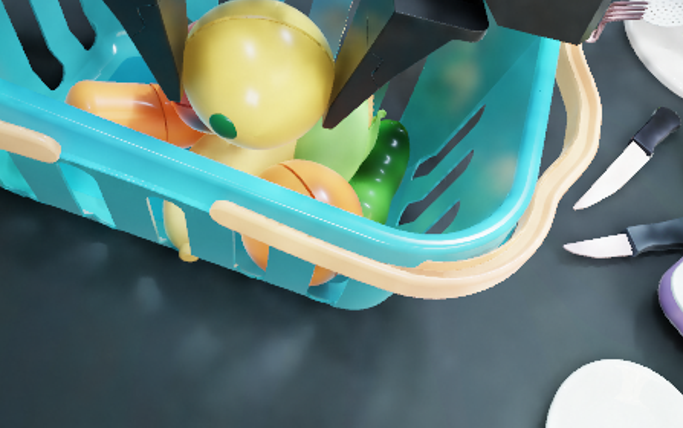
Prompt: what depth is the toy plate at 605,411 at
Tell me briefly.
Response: Relative to the camera, the toy plate at 605,411 sits at a depth of 323 mm.

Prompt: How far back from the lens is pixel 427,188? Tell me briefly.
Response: Pixel 427,188 sits 336 mm from the camera.

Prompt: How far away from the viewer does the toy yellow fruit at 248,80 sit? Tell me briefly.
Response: In camera coordinates, the toy yellow fruit at 248,80 has a depth of 208 mm.

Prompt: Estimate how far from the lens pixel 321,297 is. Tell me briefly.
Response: The estimated depth of pixel 321,297 from the camera is 322 mm.

